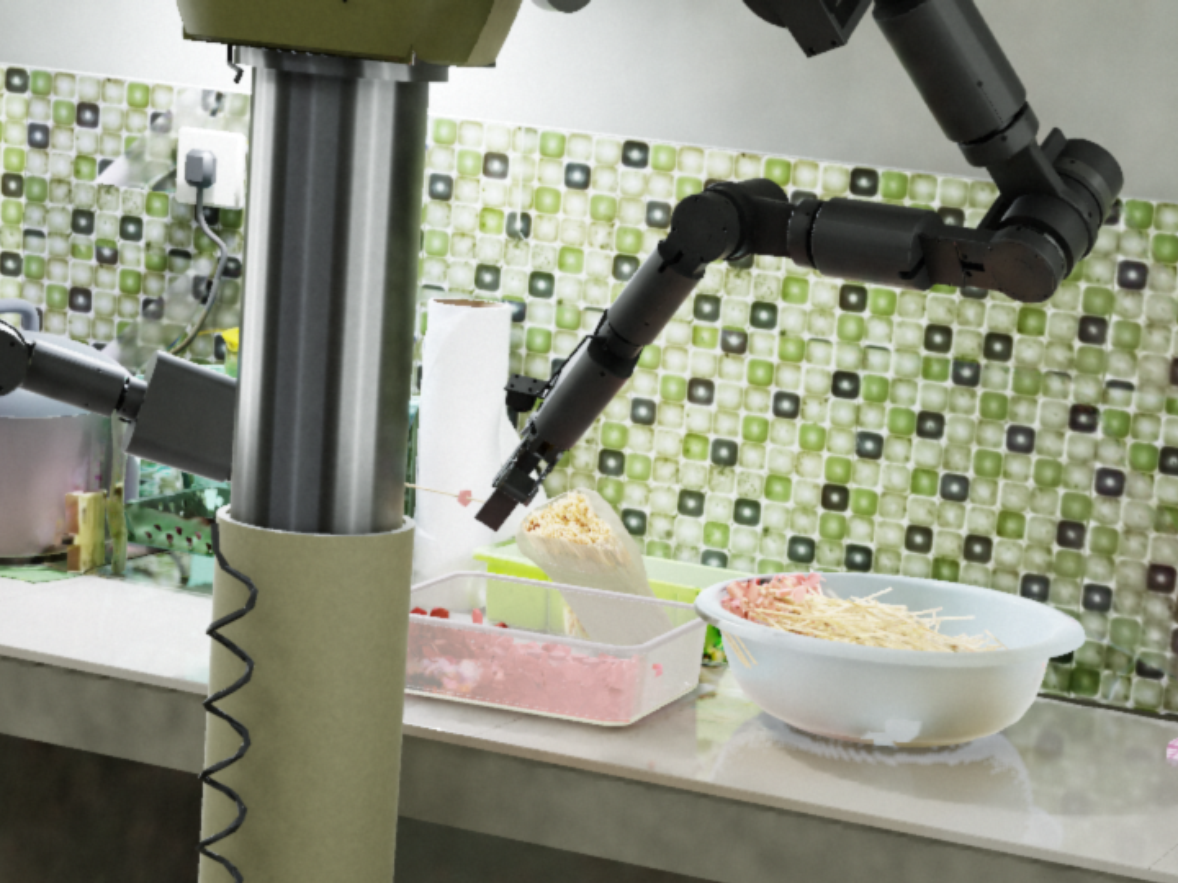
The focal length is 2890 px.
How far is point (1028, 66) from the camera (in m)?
2.787
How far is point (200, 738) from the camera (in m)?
2.574
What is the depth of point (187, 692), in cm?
257.2
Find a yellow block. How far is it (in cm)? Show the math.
Position in the image: (89, 548)
Edge pixels: (82, 570), (84, 490)
Span in pixels = √((84 − 82)² + (570 − 490)²) = 80 px
Real span ≈ 8.3 cm
Distance = focal length × real span / span in pixels = 2890 × 8.3 / 80 = 299.8 cm
